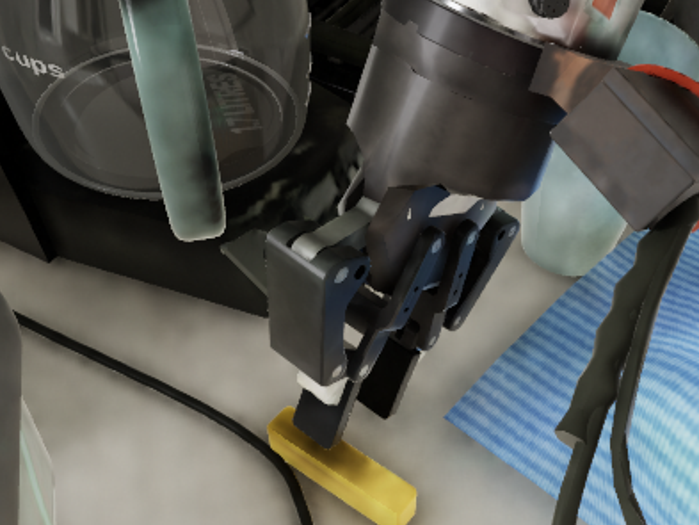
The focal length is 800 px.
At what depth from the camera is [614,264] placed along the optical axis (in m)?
0.41

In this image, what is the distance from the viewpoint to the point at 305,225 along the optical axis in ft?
0.91

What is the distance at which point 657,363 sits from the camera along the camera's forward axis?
35.9 cm

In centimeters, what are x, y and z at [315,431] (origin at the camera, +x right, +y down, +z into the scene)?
(-1.2, 7.1, 33.5)

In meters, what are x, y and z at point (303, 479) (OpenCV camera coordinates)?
(-0.019, 0.100, 0.367)

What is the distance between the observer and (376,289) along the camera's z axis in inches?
11.89

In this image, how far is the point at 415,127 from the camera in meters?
0.27

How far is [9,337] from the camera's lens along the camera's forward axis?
0.846 feet

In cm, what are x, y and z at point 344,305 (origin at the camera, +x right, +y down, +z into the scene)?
(0.0, 1.5, 27.5)

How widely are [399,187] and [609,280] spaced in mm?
175

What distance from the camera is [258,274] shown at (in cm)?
41.7

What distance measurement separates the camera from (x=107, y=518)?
0.36 metres

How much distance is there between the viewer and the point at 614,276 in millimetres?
402
